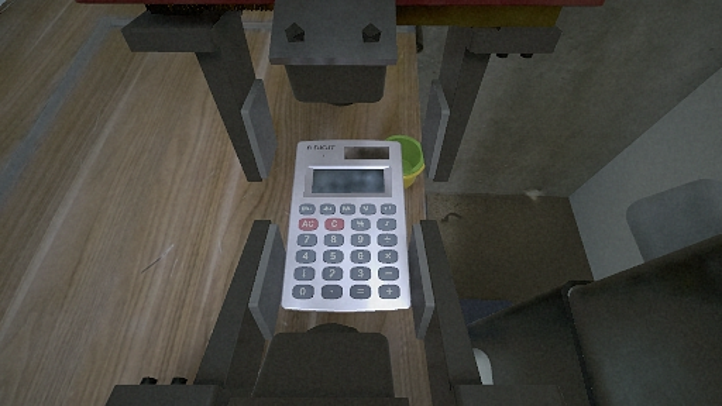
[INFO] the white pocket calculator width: 2 inches.
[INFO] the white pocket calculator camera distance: 6 inches.
